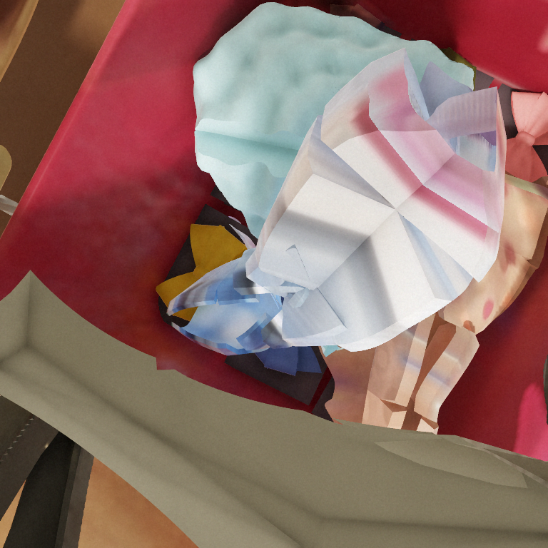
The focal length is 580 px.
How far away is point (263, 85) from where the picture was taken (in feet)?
1.07

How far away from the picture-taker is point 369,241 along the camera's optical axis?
0.27 meters

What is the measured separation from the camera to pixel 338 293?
0.942 ft

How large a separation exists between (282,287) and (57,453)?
206 mm

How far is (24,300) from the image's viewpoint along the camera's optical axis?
1.7 cm

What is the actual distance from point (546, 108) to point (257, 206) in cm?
23.0

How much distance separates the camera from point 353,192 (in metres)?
0.26

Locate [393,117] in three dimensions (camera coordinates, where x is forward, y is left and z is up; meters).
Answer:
(0.242, -0.050, 0.066)

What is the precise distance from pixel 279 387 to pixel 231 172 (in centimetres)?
16.7

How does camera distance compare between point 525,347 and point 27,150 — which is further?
point 27,150

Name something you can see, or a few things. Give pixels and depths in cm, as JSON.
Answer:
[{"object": "crumpled patterned cloth", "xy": [401, 181], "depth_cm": 25.3}]

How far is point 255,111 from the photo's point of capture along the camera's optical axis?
0.32m

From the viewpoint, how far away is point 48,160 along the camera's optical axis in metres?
0.28

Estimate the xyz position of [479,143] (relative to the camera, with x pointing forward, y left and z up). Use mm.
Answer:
(291, -103, 66)

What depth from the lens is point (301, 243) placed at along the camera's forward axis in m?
0.28

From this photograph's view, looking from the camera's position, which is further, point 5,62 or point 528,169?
point 528,169

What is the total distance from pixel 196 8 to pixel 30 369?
1.137ft

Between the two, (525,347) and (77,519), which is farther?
(525,347)
